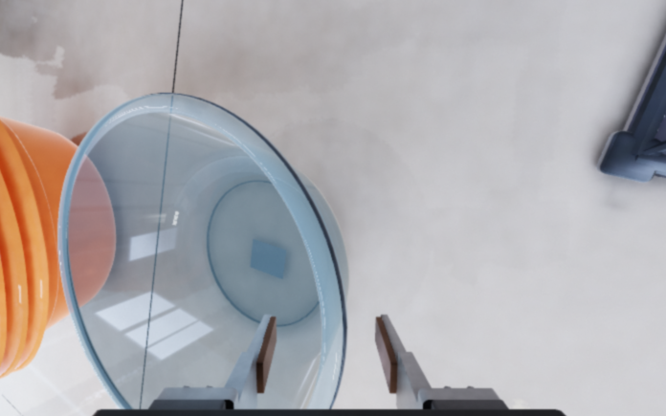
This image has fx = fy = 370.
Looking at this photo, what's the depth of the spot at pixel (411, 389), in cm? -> 13.3 cm
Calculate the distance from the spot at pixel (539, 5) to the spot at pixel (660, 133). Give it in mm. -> 97 mm
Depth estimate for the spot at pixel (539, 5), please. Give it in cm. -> 21.9 cm
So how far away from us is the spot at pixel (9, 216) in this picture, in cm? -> 28.3 cm
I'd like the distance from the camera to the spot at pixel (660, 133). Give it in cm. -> 19.2 cm
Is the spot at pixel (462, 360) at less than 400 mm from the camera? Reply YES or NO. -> YES
